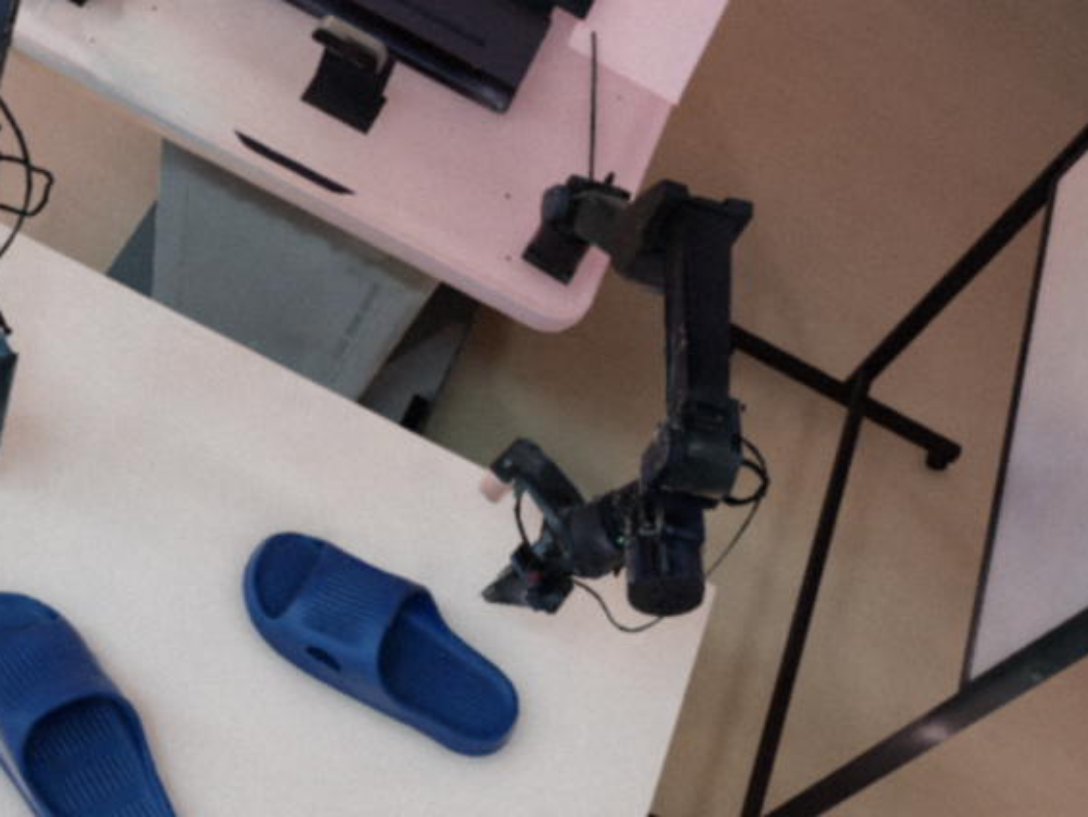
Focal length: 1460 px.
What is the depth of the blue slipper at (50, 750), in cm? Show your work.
Physical size ≈ 11.1 cm
Opposite edges: (9, 779), (126, 698)
Size in pixels = √((126 − 9)² + (779 − 698)²) = 142 px
Distance from the camera = focal length × physical size / size in pixels = 1460 × 11.1 / 142 = 114.1 cm
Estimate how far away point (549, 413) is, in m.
2.491
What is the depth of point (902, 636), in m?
2.544
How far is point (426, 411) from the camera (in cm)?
223.3
